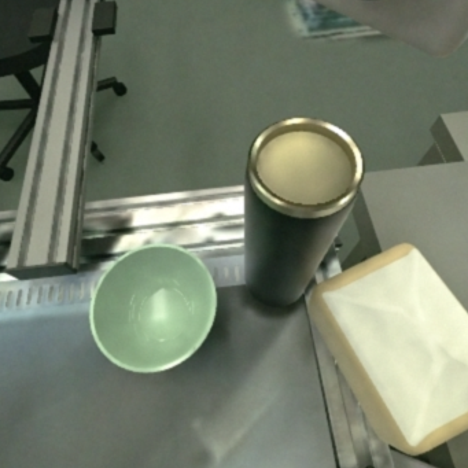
**Please check if the green bowl's width goes beyond 7 centimetres. Return a boolean.**
true

**Determine the physical width of the dark flask. Give it in cm. No need to be exact. Spell it out.**
six centimetres

**Report the depth value at the dark flask. Give it in cm. No need to be exact. Spell it out.**
seventeen centimetres

